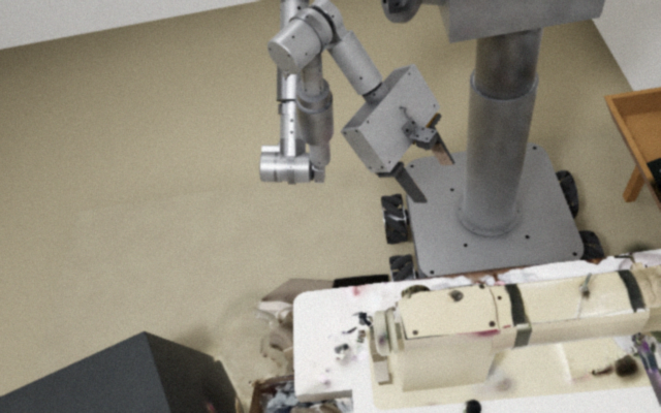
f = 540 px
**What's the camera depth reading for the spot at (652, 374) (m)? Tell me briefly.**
Approximately 0.94m.

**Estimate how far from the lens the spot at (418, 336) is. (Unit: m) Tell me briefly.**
Roughly 0.83m.

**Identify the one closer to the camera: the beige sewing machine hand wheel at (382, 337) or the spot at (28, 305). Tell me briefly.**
It's the beige sewing machine hand wheel at (382, 337).

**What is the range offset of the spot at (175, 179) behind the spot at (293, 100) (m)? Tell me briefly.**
I'd say 1.44m.

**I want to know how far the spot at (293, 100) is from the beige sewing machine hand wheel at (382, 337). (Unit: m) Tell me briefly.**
The distance is about 0.46m.

